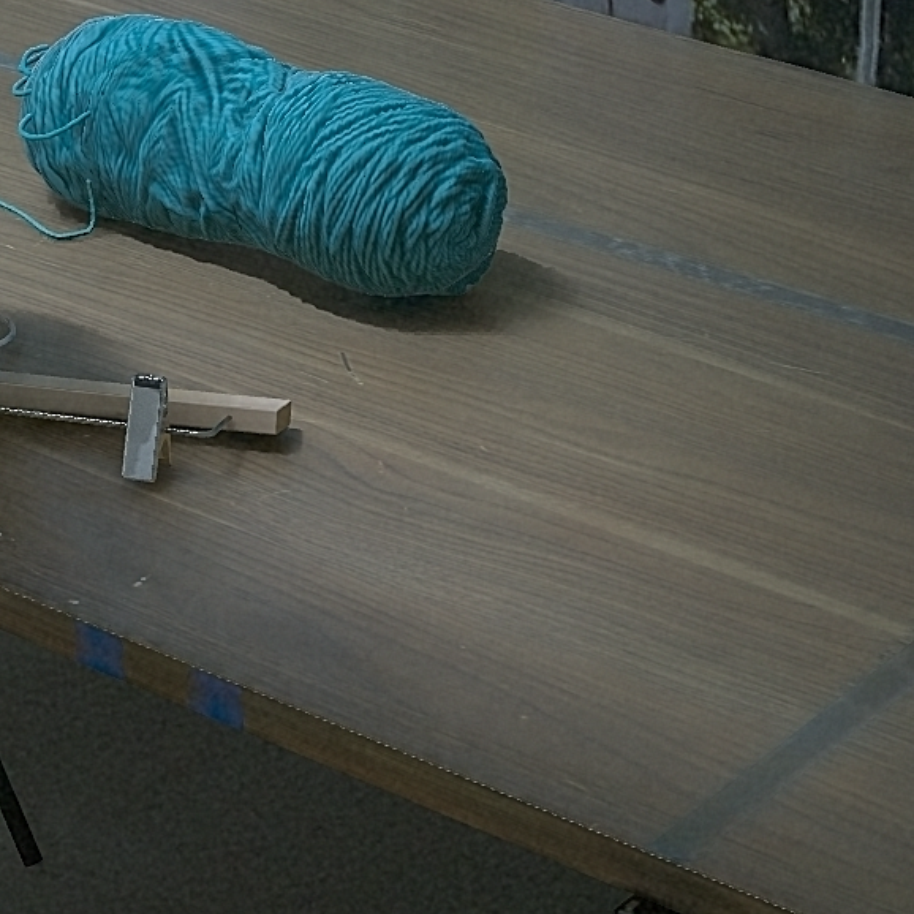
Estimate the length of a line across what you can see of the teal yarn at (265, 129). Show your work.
Actual size ~ 9.9 cm
Opposite edges: (232, 243), (286, 63)
Apparent size = sqrt((286 - 232)**2 + (243 - 63)**2) = 188 px
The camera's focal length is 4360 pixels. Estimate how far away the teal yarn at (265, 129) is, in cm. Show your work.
Distance = focal length * actual size / apparent size = 4360 * 9.9 / 188 = 229.6 cm
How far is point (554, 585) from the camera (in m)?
1.995
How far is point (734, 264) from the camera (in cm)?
229.0
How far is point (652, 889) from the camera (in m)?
1.806
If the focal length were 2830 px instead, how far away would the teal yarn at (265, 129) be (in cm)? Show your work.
Distance = focal length * actual size / apparent size = 2830 * 9.9 / 188 = 149.0 cm
